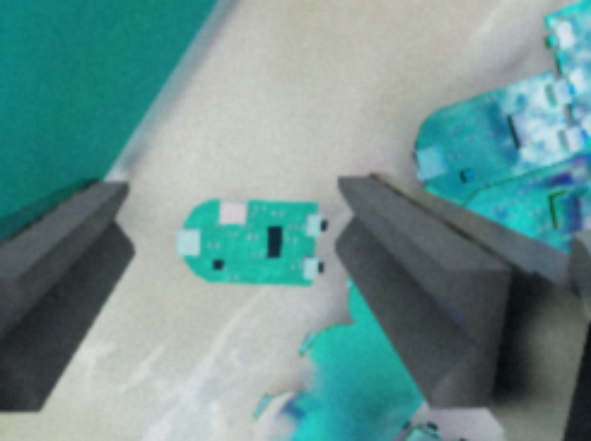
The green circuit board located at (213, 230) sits 127 mm from the camera.
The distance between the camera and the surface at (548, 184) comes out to 128 mm.
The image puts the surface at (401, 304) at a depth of 79 mm.
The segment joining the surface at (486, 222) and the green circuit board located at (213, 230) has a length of 73 mm.
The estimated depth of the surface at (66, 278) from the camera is 76 mm.
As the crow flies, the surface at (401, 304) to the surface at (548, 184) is 71 mm.
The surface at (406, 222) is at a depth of 77 mm.
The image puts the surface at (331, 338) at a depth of 133 mm.
